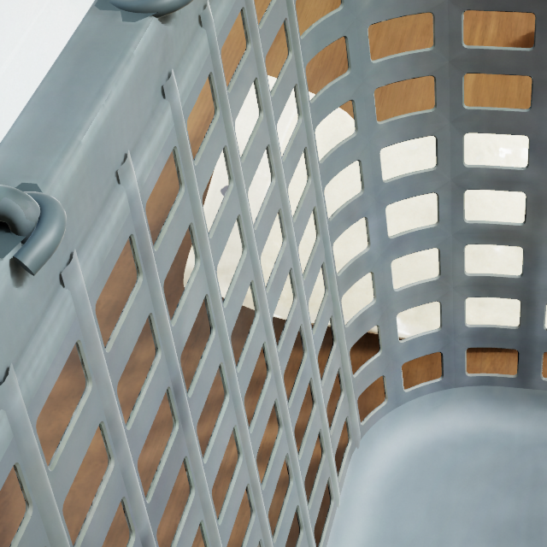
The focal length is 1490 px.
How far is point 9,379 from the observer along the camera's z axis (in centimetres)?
26.9

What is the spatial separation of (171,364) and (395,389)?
0.726 ft

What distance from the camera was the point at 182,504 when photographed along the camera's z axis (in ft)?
1.946

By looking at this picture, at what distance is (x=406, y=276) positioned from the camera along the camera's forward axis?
66.7 centimetres

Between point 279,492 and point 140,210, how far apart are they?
0.285 metres

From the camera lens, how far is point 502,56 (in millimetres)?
500

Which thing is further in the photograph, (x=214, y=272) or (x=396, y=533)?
(x=396, y=533)

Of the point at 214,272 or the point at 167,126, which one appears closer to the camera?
the point at 167,126

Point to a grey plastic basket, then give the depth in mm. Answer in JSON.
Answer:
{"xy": [477, 465], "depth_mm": 561}

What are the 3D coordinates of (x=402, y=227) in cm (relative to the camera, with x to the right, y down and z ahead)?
(5.9, -2.1, 67.8)

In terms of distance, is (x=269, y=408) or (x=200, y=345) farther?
(x=200, y=345)

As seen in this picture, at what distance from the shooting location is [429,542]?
53.2 centimetres

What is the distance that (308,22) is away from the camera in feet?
2.980

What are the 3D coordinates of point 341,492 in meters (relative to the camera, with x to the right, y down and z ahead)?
(0.024, 0.079, 0.534)

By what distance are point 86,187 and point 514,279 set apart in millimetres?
273

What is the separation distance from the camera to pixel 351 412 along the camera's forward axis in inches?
21.35

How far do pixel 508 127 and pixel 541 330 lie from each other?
8.5 cm

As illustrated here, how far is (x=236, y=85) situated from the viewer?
405mm
